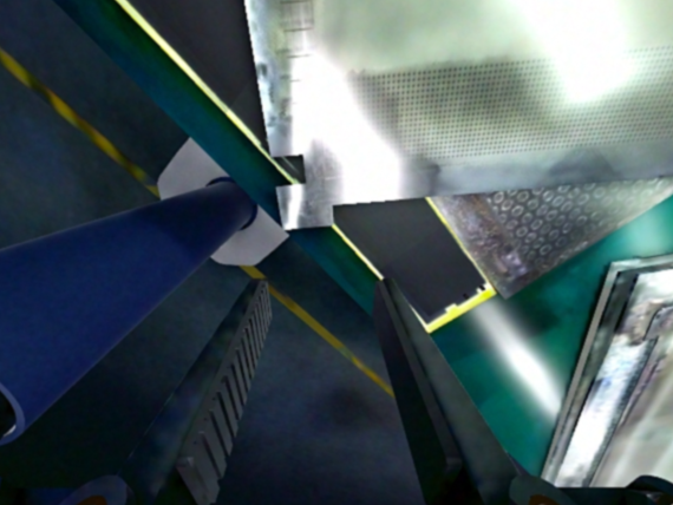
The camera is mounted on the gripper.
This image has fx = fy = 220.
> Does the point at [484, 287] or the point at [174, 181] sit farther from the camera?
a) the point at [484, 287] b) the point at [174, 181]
b
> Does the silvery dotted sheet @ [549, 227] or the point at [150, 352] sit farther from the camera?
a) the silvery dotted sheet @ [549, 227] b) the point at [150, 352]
b
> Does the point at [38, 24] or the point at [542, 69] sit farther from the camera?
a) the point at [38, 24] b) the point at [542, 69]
a
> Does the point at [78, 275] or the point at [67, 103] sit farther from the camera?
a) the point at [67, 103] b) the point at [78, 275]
a
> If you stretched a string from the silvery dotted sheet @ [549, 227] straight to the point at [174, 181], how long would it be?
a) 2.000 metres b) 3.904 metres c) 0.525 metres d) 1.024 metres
d
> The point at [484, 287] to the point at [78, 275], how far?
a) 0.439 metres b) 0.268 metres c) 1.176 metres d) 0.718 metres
a
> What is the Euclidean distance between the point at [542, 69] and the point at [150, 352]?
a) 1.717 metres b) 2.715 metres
a
